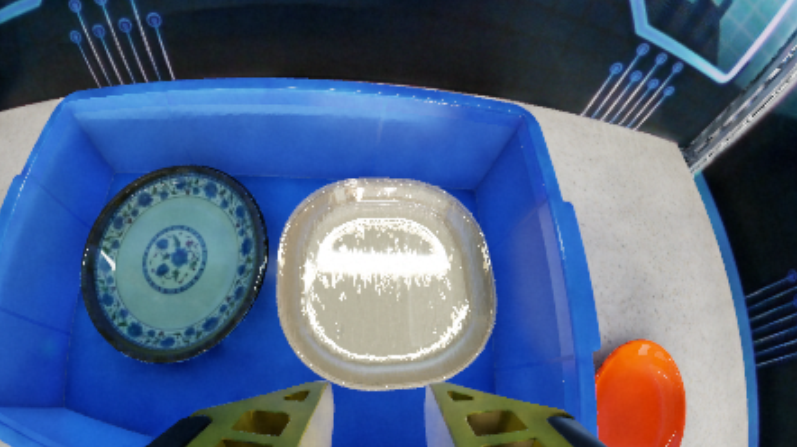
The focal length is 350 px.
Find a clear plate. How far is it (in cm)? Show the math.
Pixel: (372, 283)
Edge pixels: (277, 283), (493, 283)
Size in the image = 493 - 277 = 216 px
Physical size: about 14.3 cm
Depth = focal length * physical size / size in the image = 350 * 14.3 / 216 = 23.2 cm
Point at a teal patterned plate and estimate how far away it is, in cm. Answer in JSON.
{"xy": [175, 298], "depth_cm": 20.9}
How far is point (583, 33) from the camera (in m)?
0.276
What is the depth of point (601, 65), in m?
0.310
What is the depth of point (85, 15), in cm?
21.4
